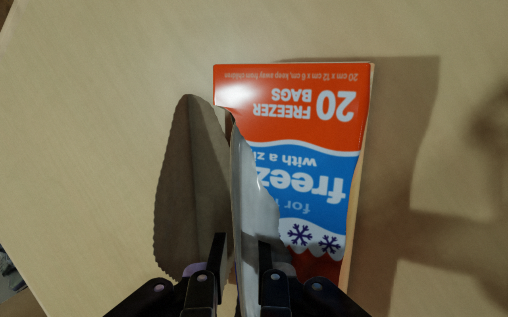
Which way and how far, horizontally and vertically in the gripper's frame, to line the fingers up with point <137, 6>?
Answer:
Left by 84 mm, up by 153 mm
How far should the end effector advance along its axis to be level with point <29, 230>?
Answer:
200 mm
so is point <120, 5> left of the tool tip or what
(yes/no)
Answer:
Yes
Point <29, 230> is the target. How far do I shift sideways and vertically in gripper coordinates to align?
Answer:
Left by 316 mm, down by 114 mm
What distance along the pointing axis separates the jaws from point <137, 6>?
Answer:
93 mm
